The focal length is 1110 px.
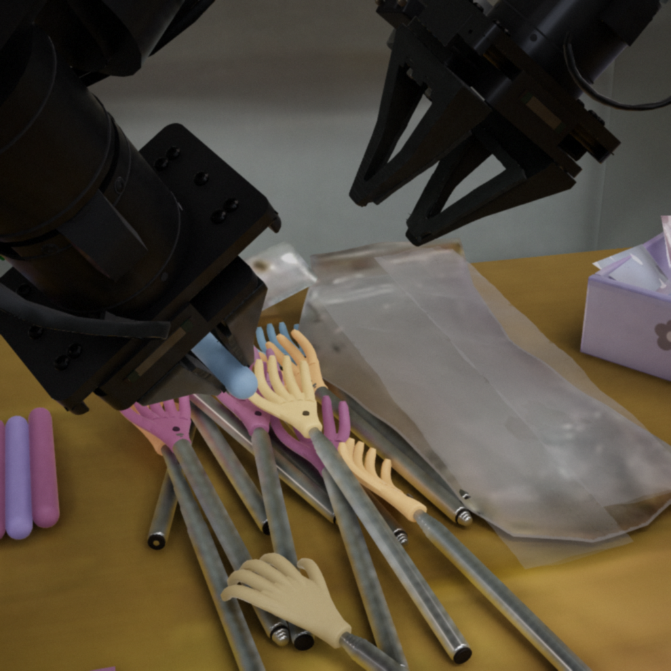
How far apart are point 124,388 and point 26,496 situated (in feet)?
0.621

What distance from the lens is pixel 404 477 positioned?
22.80 inches

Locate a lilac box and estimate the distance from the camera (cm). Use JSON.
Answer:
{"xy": [633, 329], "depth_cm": 69.3}

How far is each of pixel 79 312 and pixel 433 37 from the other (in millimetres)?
212

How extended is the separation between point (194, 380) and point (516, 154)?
7.73 inches

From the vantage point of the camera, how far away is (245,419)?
58.9 centimetres

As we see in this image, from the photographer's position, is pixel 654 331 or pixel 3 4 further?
pixel 654 331

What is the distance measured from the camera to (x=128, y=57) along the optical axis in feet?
1.144

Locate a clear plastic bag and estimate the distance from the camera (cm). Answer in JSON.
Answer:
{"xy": [502, 382], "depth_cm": 62.5}

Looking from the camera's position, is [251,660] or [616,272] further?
[616,272]

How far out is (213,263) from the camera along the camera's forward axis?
0.386 meters

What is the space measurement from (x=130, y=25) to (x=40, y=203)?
59mm

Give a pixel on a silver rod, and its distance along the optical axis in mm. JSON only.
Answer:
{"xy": [153, 539], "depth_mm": 528}

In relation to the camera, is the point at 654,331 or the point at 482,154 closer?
the point at 482,154

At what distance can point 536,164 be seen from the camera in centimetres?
51.0

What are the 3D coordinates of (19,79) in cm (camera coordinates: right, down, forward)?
(-8.6, -7.0, 30.2)

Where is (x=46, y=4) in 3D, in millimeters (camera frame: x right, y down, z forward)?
(-85, -98, 328)

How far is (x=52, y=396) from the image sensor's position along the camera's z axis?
382mm

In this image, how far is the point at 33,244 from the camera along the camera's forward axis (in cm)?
34.3

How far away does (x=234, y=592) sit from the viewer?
1.524 ft

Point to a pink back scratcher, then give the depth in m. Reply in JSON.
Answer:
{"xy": [157, 419], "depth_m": 0.590}
